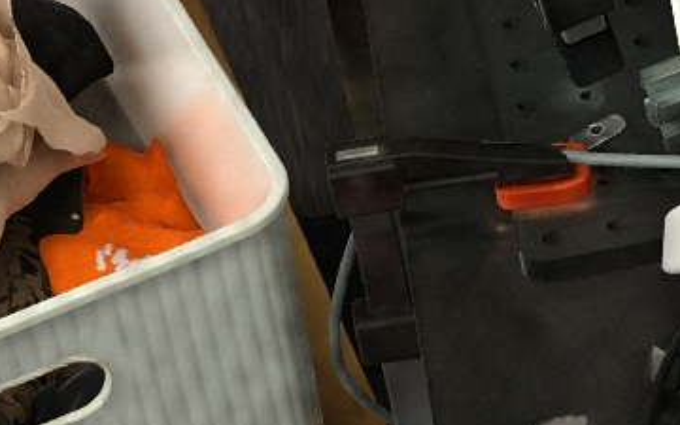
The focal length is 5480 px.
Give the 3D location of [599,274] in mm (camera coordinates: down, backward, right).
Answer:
(24, -2124, 101)

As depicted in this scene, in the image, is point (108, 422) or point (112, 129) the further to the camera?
point (112, 129)

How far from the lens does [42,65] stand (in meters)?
2.396

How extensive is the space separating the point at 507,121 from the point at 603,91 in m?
0.041

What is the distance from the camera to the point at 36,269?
2303 mm

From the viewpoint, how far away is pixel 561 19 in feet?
6.783

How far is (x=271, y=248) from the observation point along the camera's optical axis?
7.111 ft

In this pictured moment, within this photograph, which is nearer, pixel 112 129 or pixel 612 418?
pixel 612 418

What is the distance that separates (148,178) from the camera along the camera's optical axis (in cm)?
237.3

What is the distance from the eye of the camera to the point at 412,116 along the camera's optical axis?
2205 millimetres

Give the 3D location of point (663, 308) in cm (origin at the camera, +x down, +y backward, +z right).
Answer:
(3.7, -210.5, 12.5)

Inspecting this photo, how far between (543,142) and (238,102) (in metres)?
0.128

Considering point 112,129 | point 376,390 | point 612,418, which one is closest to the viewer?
point 612,418

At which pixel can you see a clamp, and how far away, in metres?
[374, 178], 2.124 metres

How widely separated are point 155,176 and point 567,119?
263mm

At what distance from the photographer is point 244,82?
2898 millimetres

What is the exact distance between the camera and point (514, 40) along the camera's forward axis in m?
2.209

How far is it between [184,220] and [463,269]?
0.239 metres
